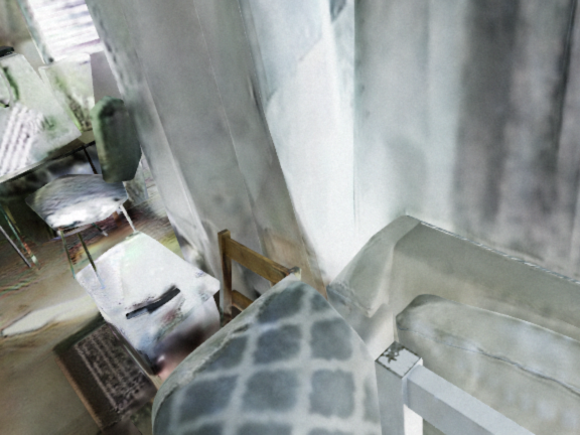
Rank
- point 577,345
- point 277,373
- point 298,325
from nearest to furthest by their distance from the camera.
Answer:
point 577,345, point 277,373, point 298,325

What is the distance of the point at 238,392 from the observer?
2.257ft

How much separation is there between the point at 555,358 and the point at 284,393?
0.381m

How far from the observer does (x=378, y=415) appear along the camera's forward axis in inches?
28.13

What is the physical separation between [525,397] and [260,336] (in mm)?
418

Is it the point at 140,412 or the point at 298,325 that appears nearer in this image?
the point at 298,325

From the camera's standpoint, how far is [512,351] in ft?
1.946

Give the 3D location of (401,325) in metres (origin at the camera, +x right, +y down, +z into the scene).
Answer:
(0.168, 0.166, 0.667)

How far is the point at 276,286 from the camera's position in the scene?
0.881 meters

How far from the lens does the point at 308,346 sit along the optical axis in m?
0.757

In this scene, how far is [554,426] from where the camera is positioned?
53.9 centimetres

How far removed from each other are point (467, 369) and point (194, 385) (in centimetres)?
42.4

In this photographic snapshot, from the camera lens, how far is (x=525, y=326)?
0.616m

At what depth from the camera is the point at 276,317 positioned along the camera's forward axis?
81.3 cm

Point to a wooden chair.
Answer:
(225, 249)

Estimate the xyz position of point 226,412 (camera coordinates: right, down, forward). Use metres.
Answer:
(-0.098, 0.299, 0.659)

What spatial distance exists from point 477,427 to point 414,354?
2.97 inches

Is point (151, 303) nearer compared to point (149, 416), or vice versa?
point (149, 416)
